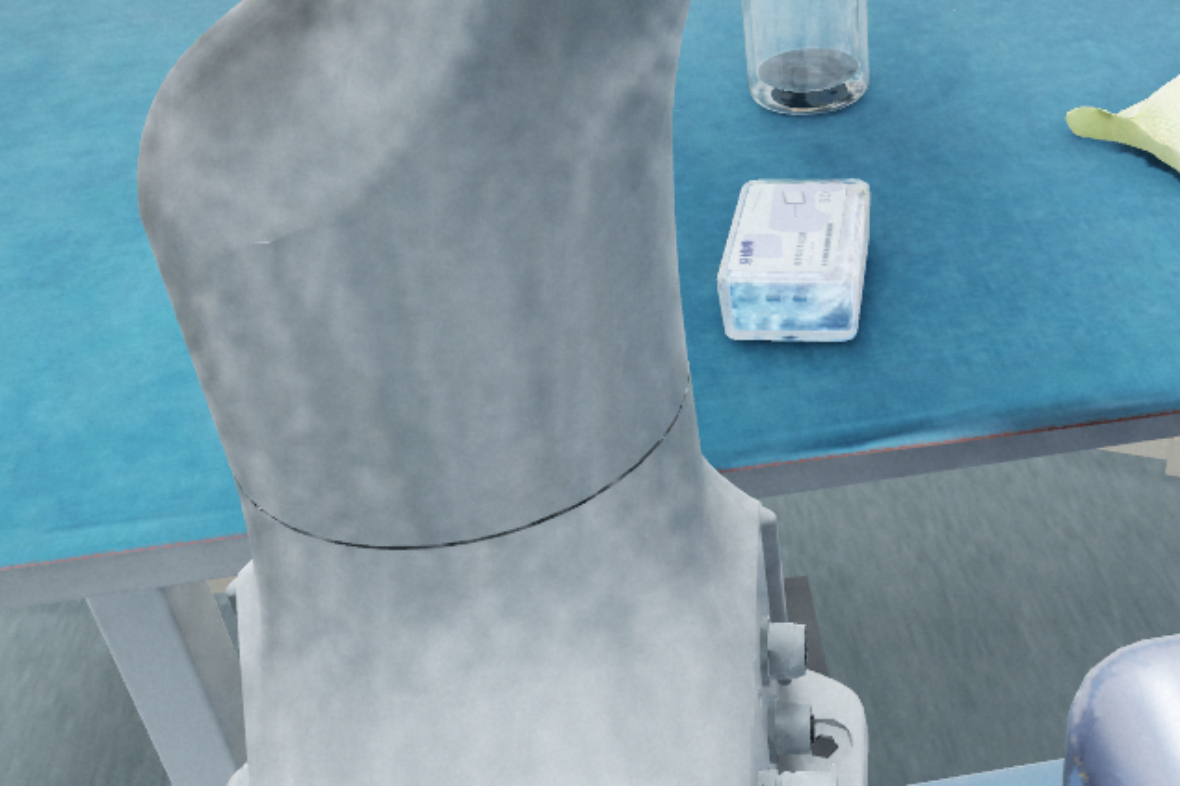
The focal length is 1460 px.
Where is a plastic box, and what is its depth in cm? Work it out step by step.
Pixel: (764, 264)
Endpoints: (723, 258), (865, 261)
Apparent size = sqrt((865 - 723)^2 + (261 - 258)^2) = 142 px
True size: about 6.0 cm
Distance from the camera = focal length * true size / apparent size = 1460 * 6.0 / 142 = 61.7 cm
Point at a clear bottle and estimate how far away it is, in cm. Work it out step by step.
Pixel: (827, 26)
Endpoints: (741, 5), (865, 1)
Apparent size = sqrt((865 - 741)^2 + (5 - 1)^2) = 124 px
True size: about 6.6 cm
Distance from the camera = focal length * true size / apparent size = 1460 * 6.6 / 124 = 77.7 cm
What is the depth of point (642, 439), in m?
0.32
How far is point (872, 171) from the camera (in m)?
0.73
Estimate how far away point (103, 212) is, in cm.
77.2
